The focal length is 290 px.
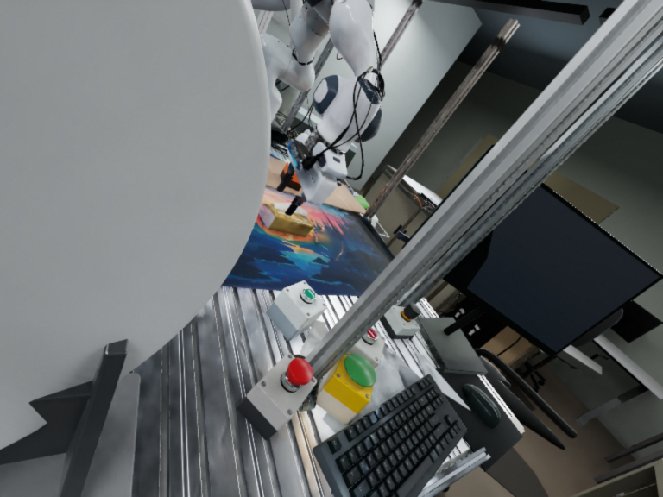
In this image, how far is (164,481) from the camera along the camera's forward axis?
300mm

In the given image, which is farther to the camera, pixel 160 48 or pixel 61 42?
pixel 160 48

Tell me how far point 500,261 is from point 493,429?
407 mm

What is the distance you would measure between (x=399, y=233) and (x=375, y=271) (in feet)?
0.768

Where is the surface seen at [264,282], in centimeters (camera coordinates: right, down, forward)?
(-14.2, 7.2, 60.7)

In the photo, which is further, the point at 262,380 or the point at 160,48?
the point at 262,380

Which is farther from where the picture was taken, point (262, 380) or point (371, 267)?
point (371, 267)

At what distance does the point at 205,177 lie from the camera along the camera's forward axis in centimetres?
18.1

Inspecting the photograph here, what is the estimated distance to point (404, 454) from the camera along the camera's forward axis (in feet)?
1.485

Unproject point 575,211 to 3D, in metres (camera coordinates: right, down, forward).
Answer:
(0.582, -0.087, 0.684)

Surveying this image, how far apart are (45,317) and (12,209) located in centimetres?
7.4

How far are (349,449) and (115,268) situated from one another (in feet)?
1.282

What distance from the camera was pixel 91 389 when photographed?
217mm

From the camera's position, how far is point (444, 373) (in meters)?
0.742

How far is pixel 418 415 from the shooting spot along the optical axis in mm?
530

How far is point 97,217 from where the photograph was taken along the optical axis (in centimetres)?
15.2

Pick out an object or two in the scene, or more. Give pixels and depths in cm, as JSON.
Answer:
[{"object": "yellow button box", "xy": [349, 381], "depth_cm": 43.6}, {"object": "mouse", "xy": [481, 398], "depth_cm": 69.5}, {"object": "black keyboard", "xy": [423, 416], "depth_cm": 53.9}, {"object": "computer monitor", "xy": [522, 272], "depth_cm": 75.1}]

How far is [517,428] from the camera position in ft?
2.445
